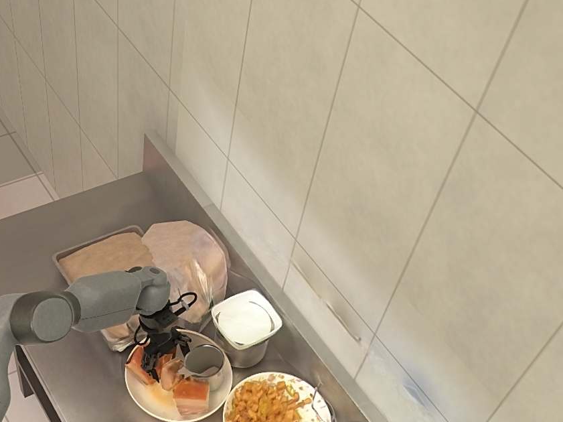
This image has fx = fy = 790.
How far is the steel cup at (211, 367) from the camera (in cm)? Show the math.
Real size ≈ 10.8 cm
Opposite edges: (190, 349), (224, 378)
Size in pixels = √((224 - 190)² + (378 - 349)²) = 45 px
Depth = focal length × real size / size in pixels = 790 × 10.8 / 45 = 189.6 cm
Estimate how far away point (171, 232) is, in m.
2.109
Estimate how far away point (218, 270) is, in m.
2.024
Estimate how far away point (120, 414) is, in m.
1.888
